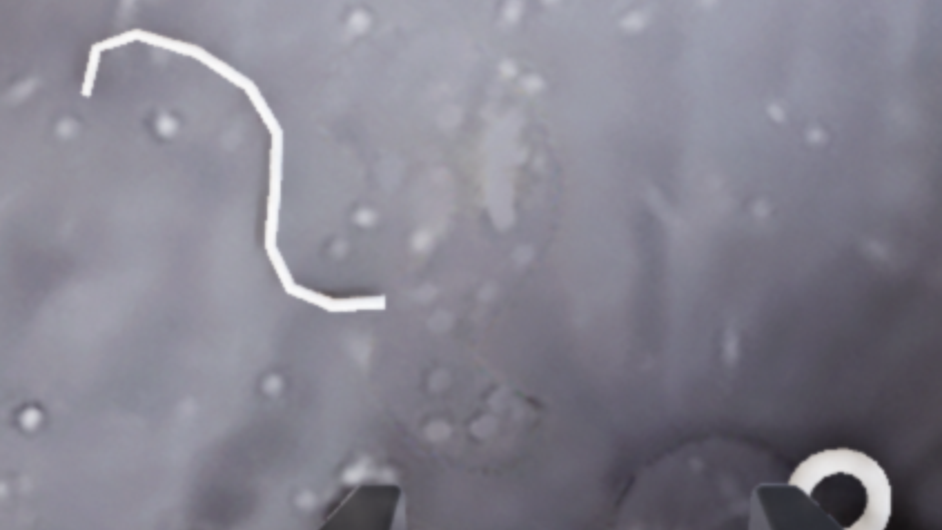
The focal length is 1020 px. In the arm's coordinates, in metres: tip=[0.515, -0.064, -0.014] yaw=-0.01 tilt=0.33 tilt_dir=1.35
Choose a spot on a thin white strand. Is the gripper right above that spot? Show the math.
Thin white strand: pixel (275, 159)
Where the gripper would land: (537, 359)
Offset right in the image ≈ -0.039 m
Offset up in the image ≈ 0.033 m
Image right, in the arm's axes = (cos(yaw), sin(yaw)) = (cos(-0.01), sin(-0.01)) = (1.000, -0.010)
Image up, in the arm's axes = (-sin(yaw), cos(yaw)) = (0.010, 1.000)
Move = offset right × image right + offset up × image up = -0.039 × (1.000, -0.010) + 0.033 × (0.010, 1.000) = (-0.039, 0.033) m
New position = tip + move = (0.515, -0.064) + (-0.039, 0.033) = (0.476, -0.031) m
Length of the move = √((-0.039)² + 0.033²) = 0.051 m
Lined up (within 0.02 m)? 0.051 ≥ 0.02, so no
